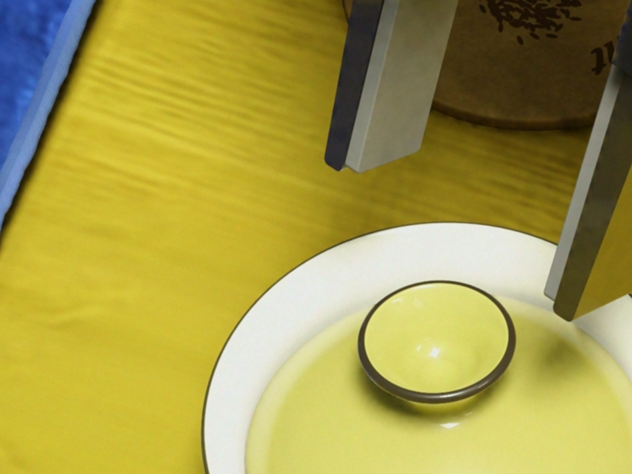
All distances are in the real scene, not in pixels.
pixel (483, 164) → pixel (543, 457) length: 5.5 inches
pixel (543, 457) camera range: 17.1 inches
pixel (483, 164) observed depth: 22.1 inches
